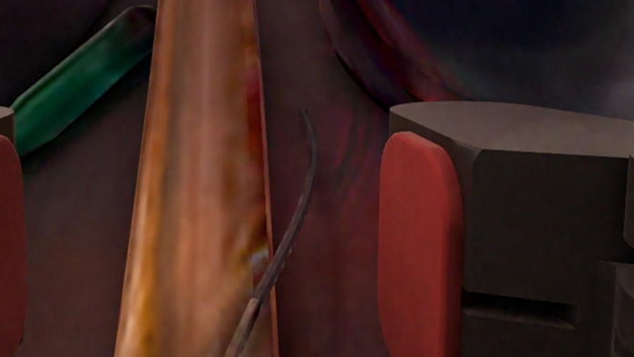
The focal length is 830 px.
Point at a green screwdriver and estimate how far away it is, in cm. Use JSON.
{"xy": [100, 51], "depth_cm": 21.4}
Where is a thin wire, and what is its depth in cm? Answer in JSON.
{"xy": [301, 207], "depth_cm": 17.4}
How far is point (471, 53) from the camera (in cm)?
19.2
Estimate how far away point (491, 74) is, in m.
0.193
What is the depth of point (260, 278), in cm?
16.5
